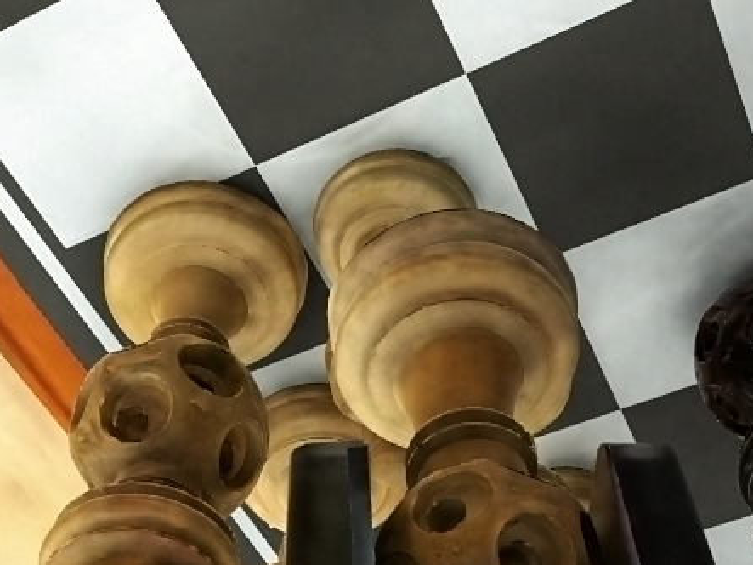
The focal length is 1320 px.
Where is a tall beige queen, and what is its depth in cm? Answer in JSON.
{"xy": [135, 530], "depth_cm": 16.9}
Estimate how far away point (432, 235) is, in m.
0.141
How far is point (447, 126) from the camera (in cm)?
22.3
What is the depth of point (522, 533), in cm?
11.2
